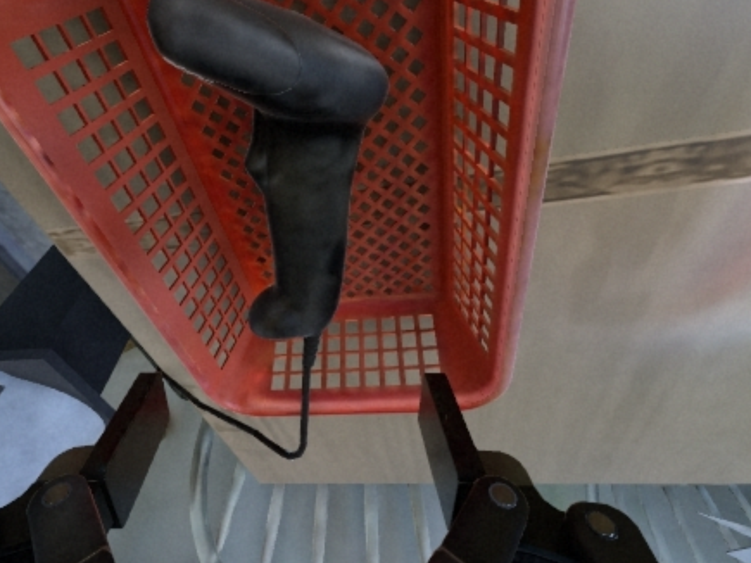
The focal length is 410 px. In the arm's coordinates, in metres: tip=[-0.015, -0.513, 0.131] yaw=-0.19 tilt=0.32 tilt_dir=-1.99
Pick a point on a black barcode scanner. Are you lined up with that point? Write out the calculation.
Black barcode scanner: pixel (297, 137)
Where the gripper would land: (310, 259)
Offset right in the image ≈ -0.004 m
Offset up in the image ≈ 0.058 m
Image right, in the arm's axes = (cos(yaw), sin(yaw)) = (cos(-0.19), sin(-0.19)) = (0.982, -0.189)
Image up, in the arm's axes = (-sin(yaw), cos(yaw)) = (0.189, 0.982)
Move = offset right · image right + offset up · image up = -0.004 · (0.982, -0.189) + 0.058 · (0.189, 0.982) = (0.007, 0.058) m
Target = tip + move = (-0.015, -0.513) + (0.007, 0.058) = (-0.008, -0.455) m
Distance to move = √(0.007² + 0.058²) = 0.058 m
Lined up (within 0.02 m)? 0.058 ≥ 0.02, so no
